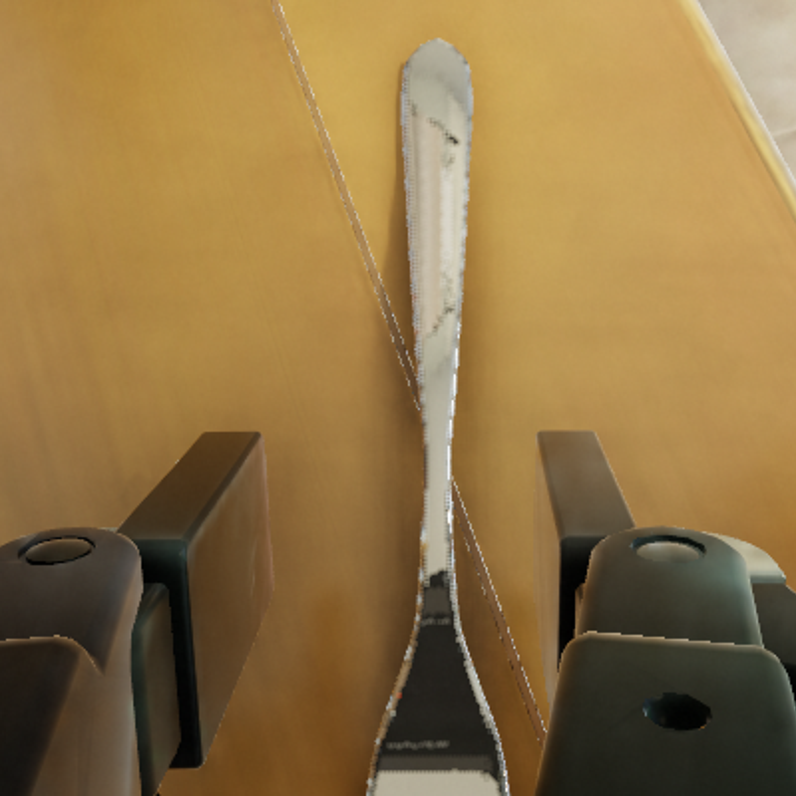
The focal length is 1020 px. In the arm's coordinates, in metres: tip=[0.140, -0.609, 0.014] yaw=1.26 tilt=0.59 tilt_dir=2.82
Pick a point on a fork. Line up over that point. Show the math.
Fork: at (432, 681)
Spot straight below the gripper: (412, 582)
Error right in the picture: about 0.003 m
Error up in the picture: about -0.017 m
Picture right, in the arm's axes = (cos(yaw), sin(yaw)) = (cos(1.26), sin(1.26)) = (0.306, 0.952)
Picture up, in the arm's axes = (-sin(yaw), cos(yaw)) = (-0.952, 0.306)
Move = error right * picture right + error up * picture up = 0.003 * (0.306, 0.952) + (-0.017) * (-0.952, 0.306) = (0.017, -0.002) m
Target = tip + move = (0.140, -0.609) + (0.017, -0.002) = (0.157, -0.611) m
Distance to move = sqrt(0.017^2 + (-0.002)^2) = 0.017 m
Lined up to begin with (within 0.02 m)? 0.017 < 0.02, so yes
